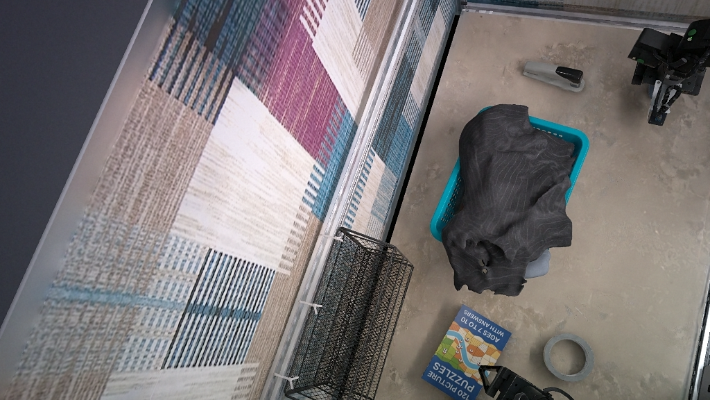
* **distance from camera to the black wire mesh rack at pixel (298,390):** 97.8 centimeters
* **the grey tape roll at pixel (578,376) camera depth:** 108.4 centimeters
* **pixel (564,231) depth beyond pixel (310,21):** 32.1 centimeters
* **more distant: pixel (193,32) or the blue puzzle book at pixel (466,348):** The blue puzzle book at pixel (466,348)
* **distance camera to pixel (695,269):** 111.5 centimeters
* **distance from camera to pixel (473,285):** 110.0 centimeters
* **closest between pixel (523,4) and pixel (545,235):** Pixel (545,235)
